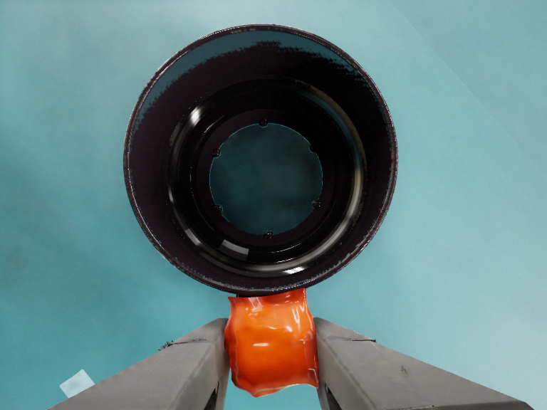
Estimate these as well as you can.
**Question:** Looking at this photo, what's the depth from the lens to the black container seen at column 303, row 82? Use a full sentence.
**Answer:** Measured from the camera, the black container seen at column 303, row 82 is 189 millimeters away.

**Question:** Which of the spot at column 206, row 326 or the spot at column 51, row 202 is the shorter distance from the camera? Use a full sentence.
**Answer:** Measured from the camera, the closer of the spot at column 206, row 326 and the spot at column 51, row 202 is the spot at column 206, row 326.

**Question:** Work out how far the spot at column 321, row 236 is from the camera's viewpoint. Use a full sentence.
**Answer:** The estimated depth of the spot at column 321, row 236 from the camera is 187 millimeters.

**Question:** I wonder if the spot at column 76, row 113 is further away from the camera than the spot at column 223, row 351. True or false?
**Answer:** True

